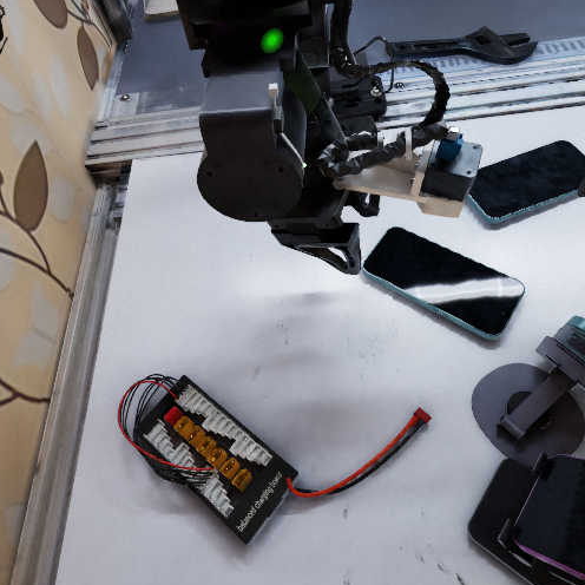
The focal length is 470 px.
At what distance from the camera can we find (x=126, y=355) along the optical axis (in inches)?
18.67

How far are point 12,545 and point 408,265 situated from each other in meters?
0.462

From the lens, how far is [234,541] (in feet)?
1.275

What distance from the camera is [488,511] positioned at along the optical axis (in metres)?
0.378

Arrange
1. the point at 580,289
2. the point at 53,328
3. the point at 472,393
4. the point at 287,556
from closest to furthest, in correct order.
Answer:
the point at 287,556 → the point at 472,393 → the point at 580,289 → the point at 53,328

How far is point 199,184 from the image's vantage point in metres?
0.246

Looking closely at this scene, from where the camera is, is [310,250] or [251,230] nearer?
[310,250]

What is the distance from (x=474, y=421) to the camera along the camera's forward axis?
41.9 centimetres

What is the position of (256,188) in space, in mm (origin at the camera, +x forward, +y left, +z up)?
(247, 20, 56)

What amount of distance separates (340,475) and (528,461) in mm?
152

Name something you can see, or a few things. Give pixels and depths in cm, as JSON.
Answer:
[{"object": "black adjustable wrench", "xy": [478, 44], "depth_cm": 64.1}, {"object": "grey phone stand", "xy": [519, 431], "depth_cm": 39.8}, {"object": "black phone", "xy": [421, 258], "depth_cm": 48.9}]

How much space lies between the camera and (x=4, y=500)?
1.403ft

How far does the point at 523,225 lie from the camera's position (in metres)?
0.510

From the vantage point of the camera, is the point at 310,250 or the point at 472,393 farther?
the point at 472,393

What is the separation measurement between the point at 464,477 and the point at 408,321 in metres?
0.142

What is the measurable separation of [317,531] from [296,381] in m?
0.123

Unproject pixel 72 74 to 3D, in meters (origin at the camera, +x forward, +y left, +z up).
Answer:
(0.610, 0.305, 0.301)

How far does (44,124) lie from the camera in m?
0.535
